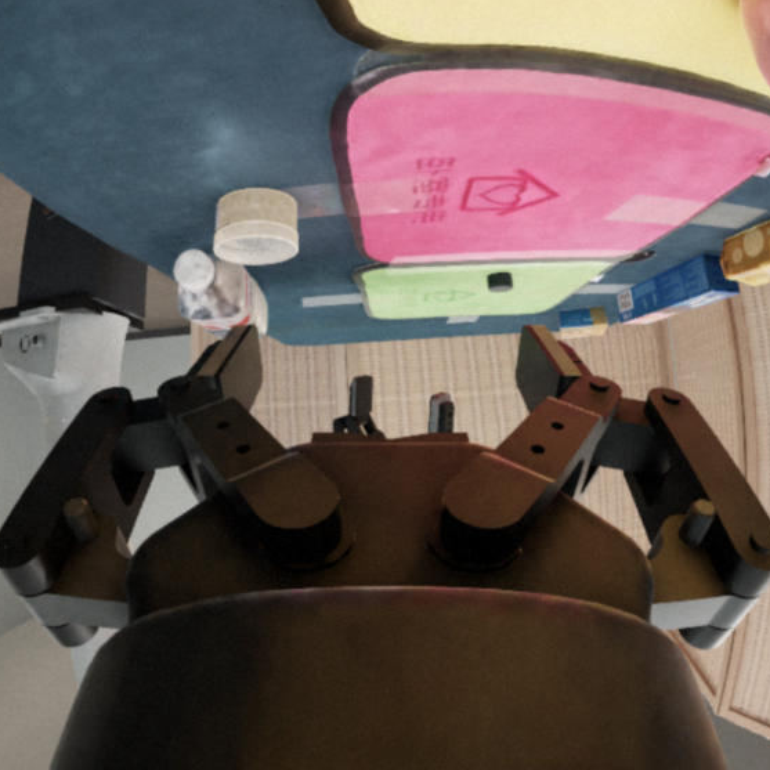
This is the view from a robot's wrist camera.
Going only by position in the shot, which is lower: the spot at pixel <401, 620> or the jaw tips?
The spot at pixel <401, 620>.
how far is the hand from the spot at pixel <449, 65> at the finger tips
Approximately 130 millimetres.
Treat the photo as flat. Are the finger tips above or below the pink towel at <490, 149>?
Below.
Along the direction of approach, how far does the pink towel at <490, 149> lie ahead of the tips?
Approximately 141 millimetres.
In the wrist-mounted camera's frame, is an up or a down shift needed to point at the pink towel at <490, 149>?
Up.
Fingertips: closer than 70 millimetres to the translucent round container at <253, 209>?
No.
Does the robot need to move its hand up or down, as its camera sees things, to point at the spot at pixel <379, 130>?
Up.
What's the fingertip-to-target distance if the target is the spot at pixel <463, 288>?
Approximately 438 millimetres.
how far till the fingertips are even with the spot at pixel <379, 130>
Approximately 119 millimetres.
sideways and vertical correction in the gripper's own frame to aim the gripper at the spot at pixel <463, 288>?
Right by 95 millimetres, down by 110 millimetres.
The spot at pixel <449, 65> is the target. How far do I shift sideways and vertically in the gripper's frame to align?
Right by 26 millimetres, up by 102 millimetres.
